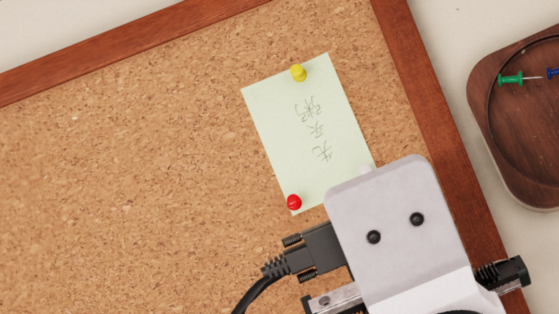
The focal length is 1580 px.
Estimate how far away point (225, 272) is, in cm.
84.3
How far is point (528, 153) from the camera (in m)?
0.833
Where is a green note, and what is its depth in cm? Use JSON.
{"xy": [331, 141], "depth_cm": 84.4}
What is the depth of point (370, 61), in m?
0.850
